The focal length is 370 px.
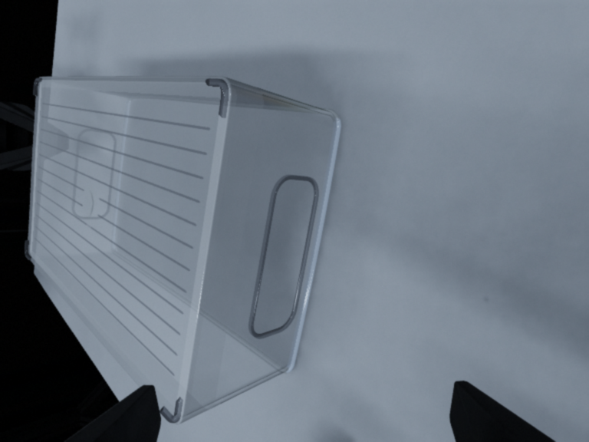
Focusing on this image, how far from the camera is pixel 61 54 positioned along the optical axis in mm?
484

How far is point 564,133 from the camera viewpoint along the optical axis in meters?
0.135

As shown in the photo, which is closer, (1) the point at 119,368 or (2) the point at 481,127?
(2) the point at 481,127

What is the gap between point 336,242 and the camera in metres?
0.201

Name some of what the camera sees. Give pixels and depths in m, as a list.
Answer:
- clear plastic bin [133, 216]: 0.191 m

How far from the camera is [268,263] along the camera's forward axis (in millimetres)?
235

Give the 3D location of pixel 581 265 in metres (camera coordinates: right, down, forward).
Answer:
(0.103, 0.016, 0.132)

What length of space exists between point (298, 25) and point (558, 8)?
13.1cm

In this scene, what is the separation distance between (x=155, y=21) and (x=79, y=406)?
1.410 metres

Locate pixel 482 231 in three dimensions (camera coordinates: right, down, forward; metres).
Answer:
(0.078, 0.004, 0.153)

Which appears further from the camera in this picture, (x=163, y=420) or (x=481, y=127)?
(x=163, y=420)

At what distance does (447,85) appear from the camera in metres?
0.162

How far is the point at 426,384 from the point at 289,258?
99 millimetres

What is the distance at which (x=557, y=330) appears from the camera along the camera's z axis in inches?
5.37

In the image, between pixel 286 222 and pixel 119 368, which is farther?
pixel 119 368

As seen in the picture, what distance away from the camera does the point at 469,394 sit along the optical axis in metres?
0.089

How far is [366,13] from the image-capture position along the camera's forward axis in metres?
0.188

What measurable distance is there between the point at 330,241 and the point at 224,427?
6.60 inches
